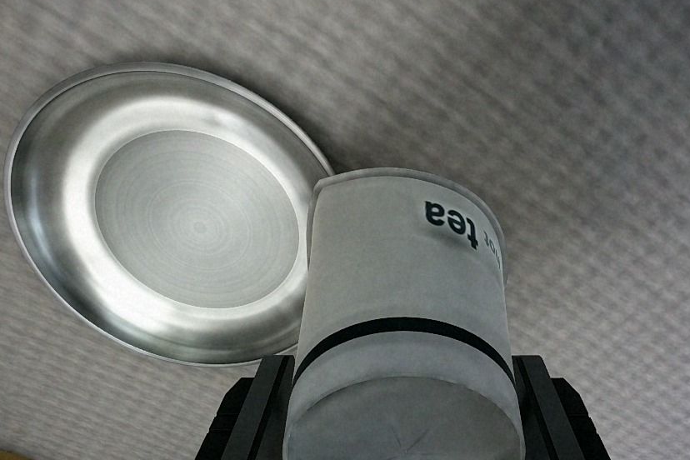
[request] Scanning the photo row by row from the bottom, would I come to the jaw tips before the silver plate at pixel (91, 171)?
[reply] yes
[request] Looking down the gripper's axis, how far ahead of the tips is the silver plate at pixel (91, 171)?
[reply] 8.4 cm
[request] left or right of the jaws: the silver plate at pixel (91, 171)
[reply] left
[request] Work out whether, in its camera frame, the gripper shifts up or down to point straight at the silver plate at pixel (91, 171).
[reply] up
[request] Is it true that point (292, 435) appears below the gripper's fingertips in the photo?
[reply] yes
